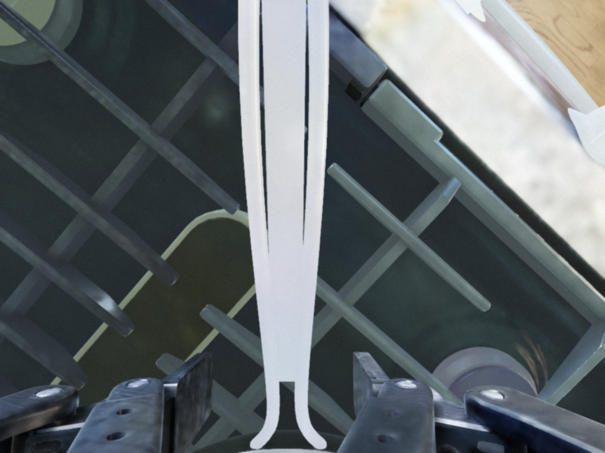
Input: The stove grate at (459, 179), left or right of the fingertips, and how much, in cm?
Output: Just about 10.4 centimeters right.
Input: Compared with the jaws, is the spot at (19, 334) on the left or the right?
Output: Left, as far as I can tell.
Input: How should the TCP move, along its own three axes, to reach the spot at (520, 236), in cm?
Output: The TCP reaches the spot at (520, 236) after a tool-frame translation of 14.4 centimeters right, 6.3 centimeters up and 6.7 centimeters forward.
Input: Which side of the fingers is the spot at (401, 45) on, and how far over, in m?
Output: 0.067 meters right to line up with the spot at (401, 45).
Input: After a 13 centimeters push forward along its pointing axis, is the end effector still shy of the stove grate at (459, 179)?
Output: No.
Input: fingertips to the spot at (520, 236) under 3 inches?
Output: No.
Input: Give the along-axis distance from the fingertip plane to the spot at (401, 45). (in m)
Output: 0.043 meters or so.
